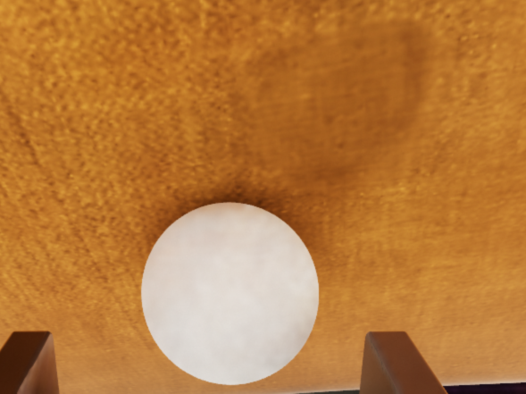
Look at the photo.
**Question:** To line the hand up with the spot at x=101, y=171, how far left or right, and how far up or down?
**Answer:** 2.4 centimetres left, then 3.5 centimetres up.

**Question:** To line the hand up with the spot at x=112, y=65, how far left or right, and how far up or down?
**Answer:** 1.8 centimetres left, then 5.8 centimetres up.

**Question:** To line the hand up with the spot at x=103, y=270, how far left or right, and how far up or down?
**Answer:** 2.8 centimetres left, then 0.3 centimetres up.

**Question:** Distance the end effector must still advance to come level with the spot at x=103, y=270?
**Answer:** Around 3.4 centimetres.

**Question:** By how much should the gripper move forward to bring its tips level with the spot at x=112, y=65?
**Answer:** Around 1.0 centimetres.

